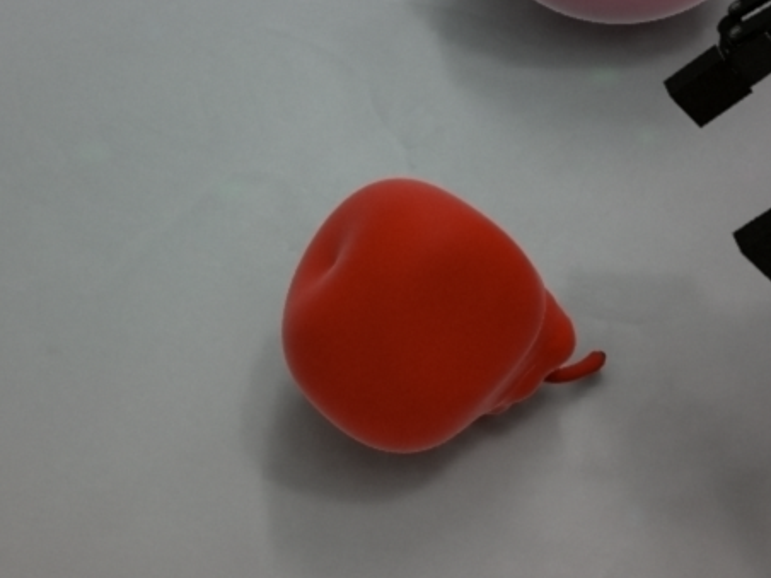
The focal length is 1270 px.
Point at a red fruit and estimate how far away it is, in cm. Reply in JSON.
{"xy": [466, 340], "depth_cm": 36.3}
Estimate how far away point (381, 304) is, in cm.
35.6
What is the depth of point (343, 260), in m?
0.370
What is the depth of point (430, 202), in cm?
36.8
